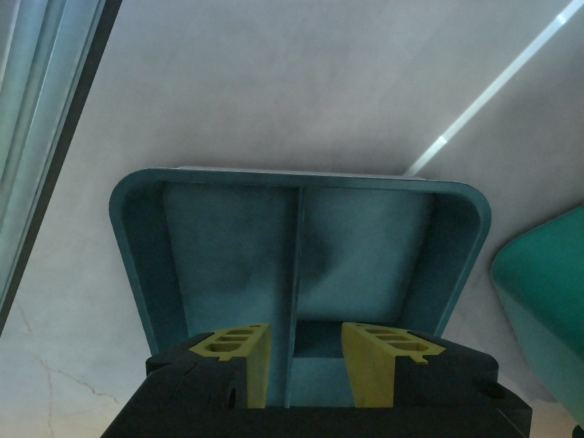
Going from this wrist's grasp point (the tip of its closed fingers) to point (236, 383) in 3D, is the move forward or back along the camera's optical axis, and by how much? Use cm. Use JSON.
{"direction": "back", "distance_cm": 7.0}

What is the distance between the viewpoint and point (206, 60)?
9.9 centimetres

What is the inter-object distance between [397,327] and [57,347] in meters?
0.241

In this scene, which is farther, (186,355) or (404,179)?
(404,179)

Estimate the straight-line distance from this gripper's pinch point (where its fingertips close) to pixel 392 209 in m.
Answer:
0.078

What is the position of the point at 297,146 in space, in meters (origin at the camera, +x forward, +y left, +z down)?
(0.115, -0.003, -0.035)

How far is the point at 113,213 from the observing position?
94mm

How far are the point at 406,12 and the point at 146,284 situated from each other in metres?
0.161

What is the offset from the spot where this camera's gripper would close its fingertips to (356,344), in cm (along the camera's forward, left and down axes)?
(-2.7, -1.9, -0.8)

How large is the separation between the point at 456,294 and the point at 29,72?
9.23 inches

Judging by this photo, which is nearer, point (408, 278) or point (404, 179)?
point (404, 179)

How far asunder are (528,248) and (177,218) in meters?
0.186

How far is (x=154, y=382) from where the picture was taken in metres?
0.049

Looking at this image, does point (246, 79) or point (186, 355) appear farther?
point (246, 79)

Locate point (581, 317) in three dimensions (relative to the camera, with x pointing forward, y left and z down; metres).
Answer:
(0.097, -0.118, 0.040)

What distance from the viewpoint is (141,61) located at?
99 mm

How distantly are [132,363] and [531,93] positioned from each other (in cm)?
29.0

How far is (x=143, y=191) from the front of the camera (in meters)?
0.102

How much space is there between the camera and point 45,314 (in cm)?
15.8

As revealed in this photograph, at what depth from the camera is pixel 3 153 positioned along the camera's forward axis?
122 mm

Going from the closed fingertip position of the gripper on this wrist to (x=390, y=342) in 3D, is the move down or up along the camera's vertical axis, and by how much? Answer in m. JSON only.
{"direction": "up", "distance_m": 0.017}

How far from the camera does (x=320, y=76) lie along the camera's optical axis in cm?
10.2

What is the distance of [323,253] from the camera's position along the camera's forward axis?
138 millimetres

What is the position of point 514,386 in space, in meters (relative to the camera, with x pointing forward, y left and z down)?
(0.200, -0.187, 0.140)

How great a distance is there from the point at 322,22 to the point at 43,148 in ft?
0.499

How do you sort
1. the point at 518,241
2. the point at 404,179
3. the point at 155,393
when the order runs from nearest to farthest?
the point at 155,393, the point at 404,179, the point at 518,241

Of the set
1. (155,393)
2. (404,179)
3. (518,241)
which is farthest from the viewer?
(518,241)
